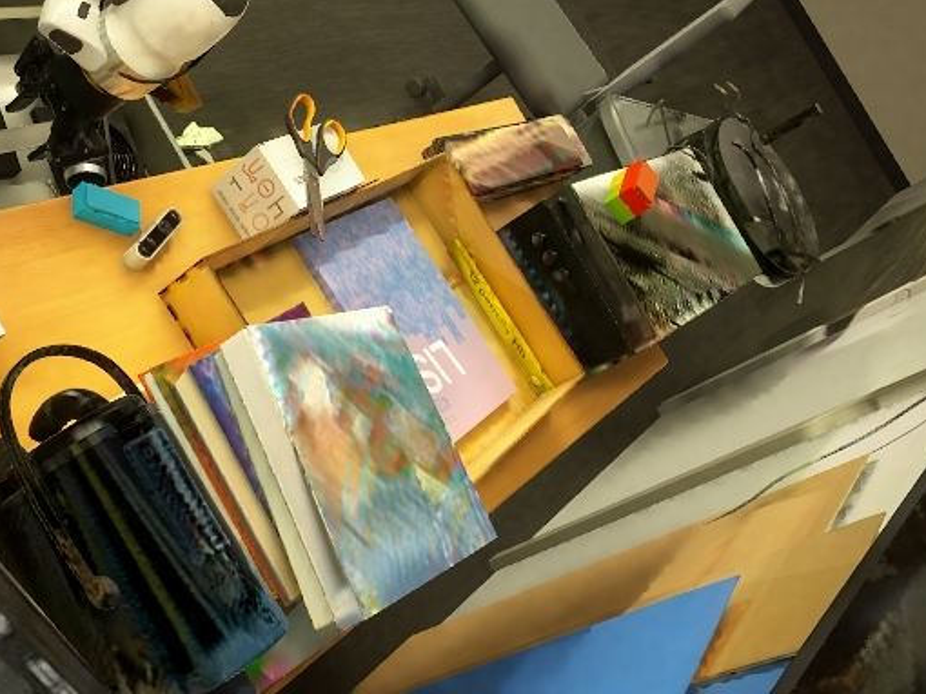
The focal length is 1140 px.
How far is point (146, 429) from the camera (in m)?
0.765
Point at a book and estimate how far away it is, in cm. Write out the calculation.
Position in the image: (295, 380)
Opposite edges: (306, 318), (419, 586)
Apparent span = √((419 − 306)² + (586 − 318)²) = 291 px
Actual span ≈ 22.8 cm
Distance = focal length × actual span ÷ apparent span = 1140 × 22.8 ÷ 291 = 89.3 cm
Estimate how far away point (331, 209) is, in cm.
132.2
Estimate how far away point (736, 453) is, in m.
2.432
